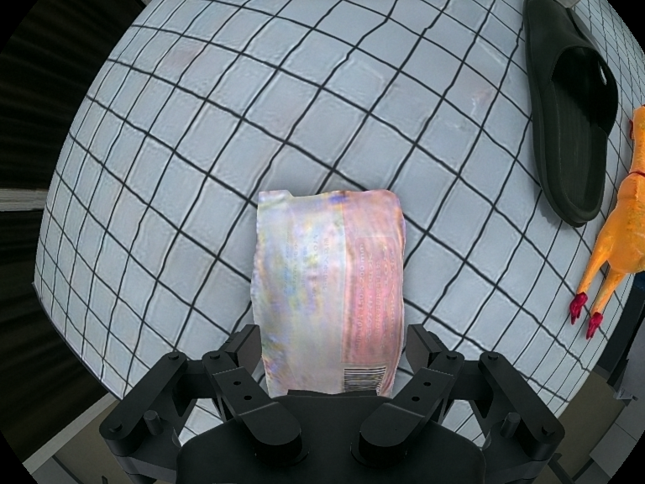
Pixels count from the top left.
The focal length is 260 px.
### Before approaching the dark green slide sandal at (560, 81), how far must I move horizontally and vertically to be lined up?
right by 0.220 metres; up by 0.210 metres

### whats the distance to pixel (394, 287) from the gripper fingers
0.047 metres

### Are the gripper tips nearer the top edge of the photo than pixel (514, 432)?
yes

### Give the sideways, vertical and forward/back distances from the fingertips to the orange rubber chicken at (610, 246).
right by 0.271 metres; up by 0.053 metres; forward by 0.007 metres

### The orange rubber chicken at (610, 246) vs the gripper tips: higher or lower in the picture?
higher

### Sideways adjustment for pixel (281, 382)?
left by 0.035 metres

